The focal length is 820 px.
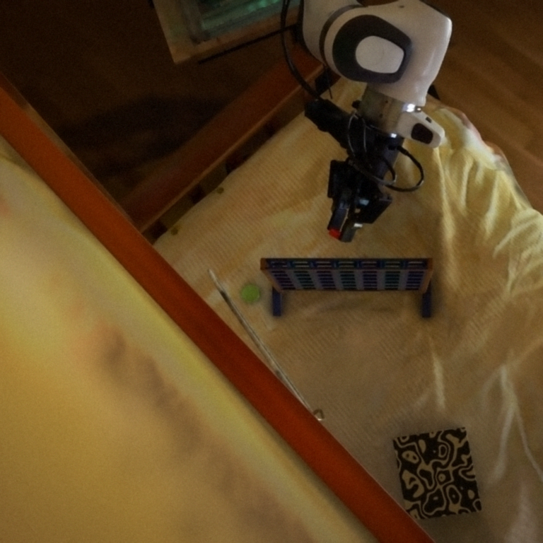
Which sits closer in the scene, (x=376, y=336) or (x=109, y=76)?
(x=376, y=336)

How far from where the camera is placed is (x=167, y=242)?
5.006 feet

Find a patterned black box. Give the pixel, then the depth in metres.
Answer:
[444, 488], 1.260 metres

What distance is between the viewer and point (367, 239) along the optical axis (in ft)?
4.860

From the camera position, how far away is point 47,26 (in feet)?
8.813

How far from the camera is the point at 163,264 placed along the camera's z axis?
460 mm

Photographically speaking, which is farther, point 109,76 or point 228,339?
point 109,76

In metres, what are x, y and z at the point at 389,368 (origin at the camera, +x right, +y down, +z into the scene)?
(0.206, 0.169, 1.427)

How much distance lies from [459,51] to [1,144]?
2.039 metres

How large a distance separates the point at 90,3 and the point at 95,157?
55.3 centimetres

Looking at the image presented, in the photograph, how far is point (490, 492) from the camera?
135.4cm

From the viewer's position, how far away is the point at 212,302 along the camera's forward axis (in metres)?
1.480

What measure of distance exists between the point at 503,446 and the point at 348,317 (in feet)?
1.109

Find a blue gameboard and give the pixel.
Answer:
[343, 276]

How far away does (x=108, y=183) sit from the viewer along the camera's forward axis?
2.490 meters

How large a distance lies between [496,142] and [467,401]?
1181mm

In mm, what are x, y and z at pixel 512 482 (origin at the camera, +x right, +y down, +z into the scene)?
(395, 346, 1349)

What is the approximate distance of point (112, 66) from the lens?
2607 millimetres

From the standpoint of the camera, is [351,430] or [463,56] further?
[463,56]
